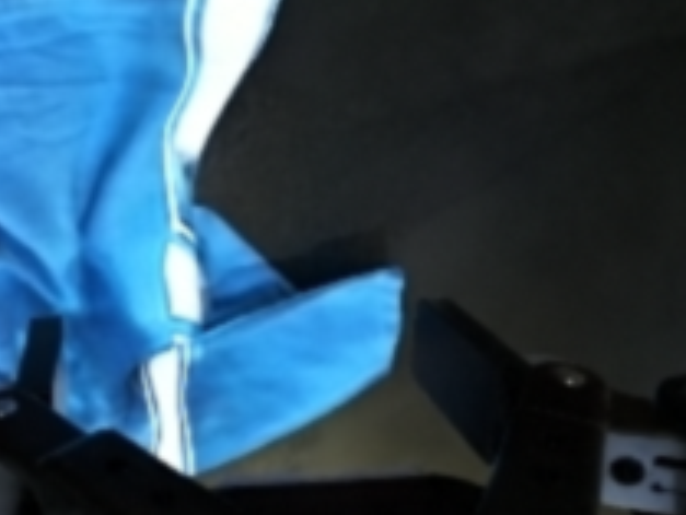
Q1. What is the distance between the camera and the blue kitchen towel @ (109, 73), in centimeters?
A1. 22.6

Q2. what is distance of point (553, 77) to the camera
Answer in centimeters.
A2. 35.6

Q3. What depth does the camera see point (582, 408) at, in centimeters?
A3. 12.3

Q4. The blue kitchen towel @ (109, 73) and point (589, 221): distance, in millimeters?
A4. 276

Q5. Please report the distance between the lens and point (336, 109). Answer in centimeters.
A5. 31.0

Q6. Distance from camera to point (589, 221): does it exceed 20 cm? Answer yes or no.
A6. yes

